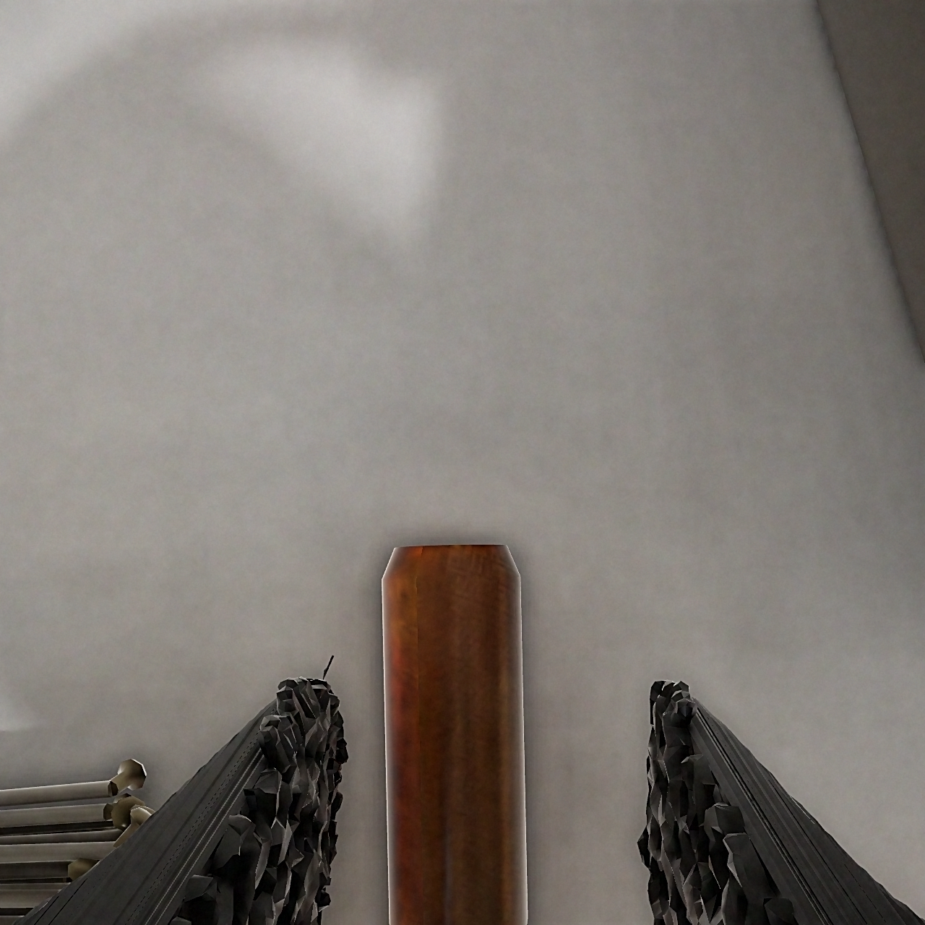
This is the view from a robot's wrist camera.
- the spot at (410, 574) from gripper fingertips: 2 centimetres
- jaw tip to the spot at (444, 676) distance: 1 centimetre
